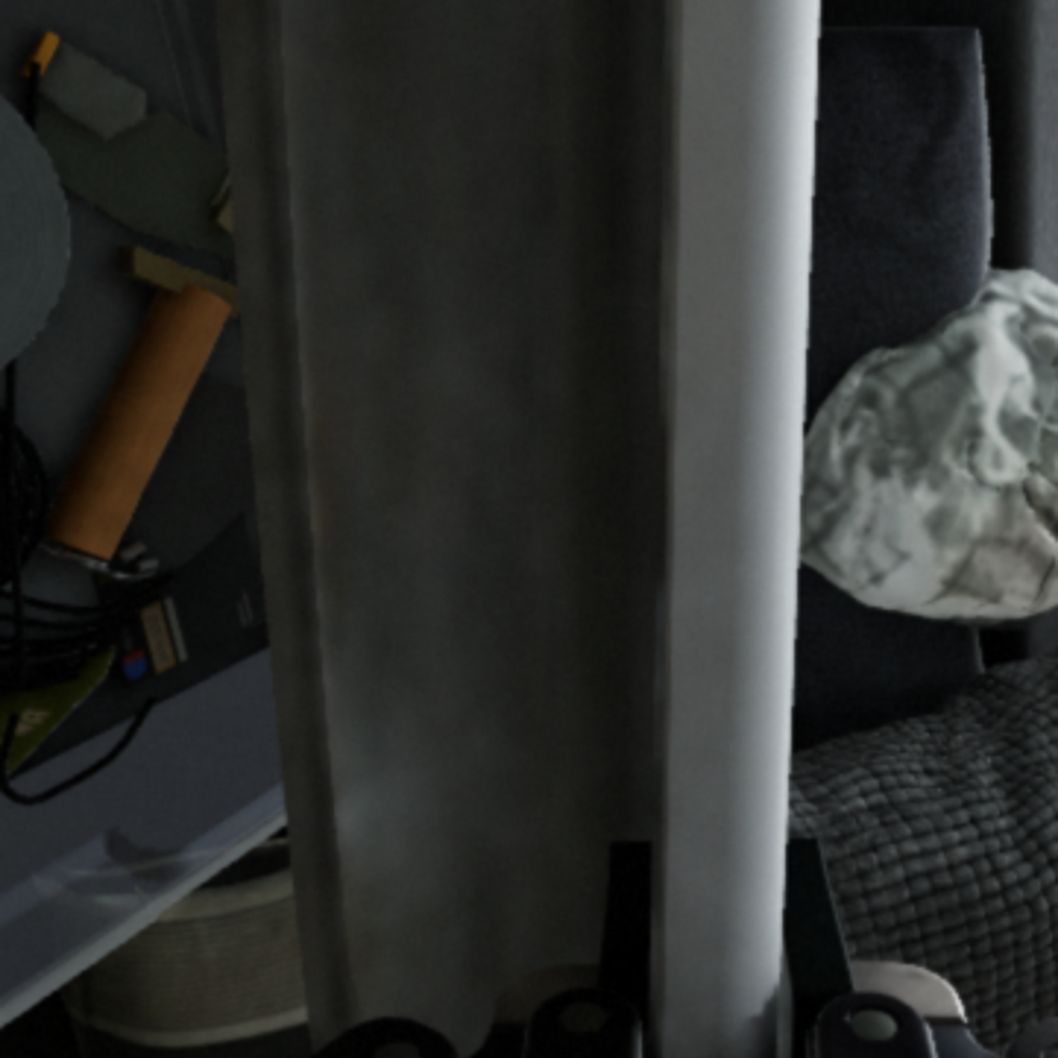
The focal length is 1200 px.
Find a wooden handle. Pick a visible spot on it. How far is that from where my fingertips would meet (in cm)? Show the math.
Where the fingertips would meet: pixel (716, 897), depth: about 16.8 cm
Wooden handle: pixel (130, 458), depth: about 65.0 cm
Ahead = object depth - fingertip depth = 65.0 - 16.8 = 48.2 cm
Right of the fingertips: about -30.1 cm
Down from the fingertips: about -8.2 cm
Straight-line distance = sqrt(ahead^2 + right^2 + down^2) = sqrt(48.2^2 + (-30.1)^2 + (-8.2)^2) = 57.4 cm
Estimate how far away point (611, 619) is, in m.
0.18
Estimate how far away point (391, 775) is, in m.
0.29
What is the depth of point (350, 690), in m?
0.34
